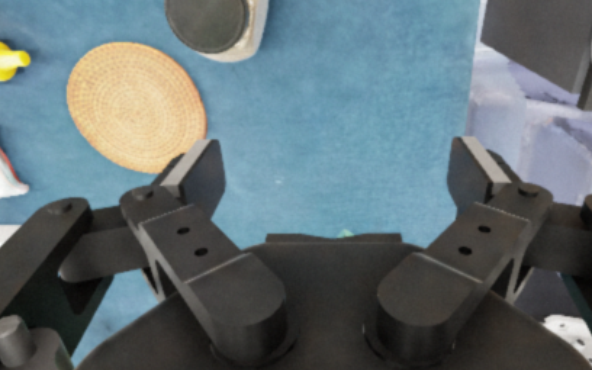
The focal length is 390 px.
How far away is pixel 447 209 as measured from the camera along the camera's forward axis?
1.633ft

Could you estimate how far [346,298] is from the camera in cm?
7.2

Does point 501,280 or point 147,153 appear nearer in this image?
point 501,280

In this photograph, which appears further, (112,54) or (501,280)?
(112,54)

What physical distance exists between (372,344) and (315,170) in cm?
43.0

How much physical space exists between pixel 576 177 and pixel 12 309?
57.1 centimetres

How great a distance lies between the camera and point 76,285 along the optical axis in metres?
0.109

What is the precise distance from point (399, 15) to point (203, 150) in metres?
0.332

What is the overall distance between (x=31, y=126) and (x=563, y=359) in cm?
57.4

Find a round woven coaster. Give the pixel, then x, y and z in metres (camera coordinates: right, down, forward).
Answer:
(137, 96), at (-0.176, -0.100, 0.461)

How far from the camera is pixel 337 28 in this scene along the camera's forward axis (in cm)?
40.4

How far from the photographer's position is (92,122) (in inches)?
19.02

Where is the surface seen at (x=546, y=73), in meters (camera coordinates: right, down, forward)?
(0.315, -0.140, 0.463)

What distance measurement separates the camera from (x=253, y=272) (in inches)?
2.65

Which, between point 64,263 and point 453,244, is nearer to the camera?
point 453,244

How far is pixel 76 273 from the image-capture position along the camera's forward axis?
108mm

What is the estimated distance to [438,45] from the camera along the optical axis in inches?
15.76

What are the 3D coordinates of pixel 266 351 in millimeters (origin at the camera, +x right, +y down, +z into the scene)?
(-4, 25, 61)
